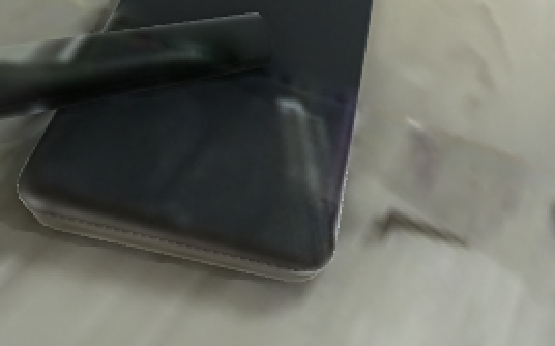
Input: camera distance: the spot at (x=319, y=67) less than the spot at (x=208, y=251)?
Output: no
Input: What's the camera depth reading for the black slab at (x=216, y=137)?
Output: Roughly 11.8 cm.
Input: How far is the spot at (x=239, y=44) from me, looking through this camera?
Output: 11.7 cm from the camera.
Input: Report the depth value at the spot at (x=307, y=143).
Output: 12.2 cm or so.
